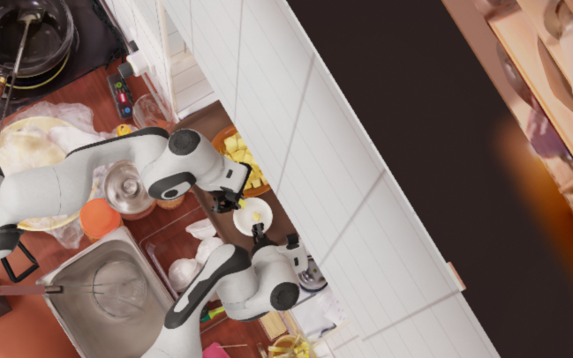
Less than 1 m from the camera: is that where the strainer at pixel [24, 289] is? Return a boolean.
false
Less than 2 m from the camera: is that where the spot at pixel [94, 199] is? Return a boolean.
false
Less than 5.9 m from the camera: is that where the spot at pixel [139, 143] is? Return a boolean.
true
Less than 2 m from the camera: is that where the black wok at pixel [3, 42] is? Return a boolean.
false
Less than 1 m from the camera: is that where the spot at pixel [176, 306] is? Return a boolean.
false
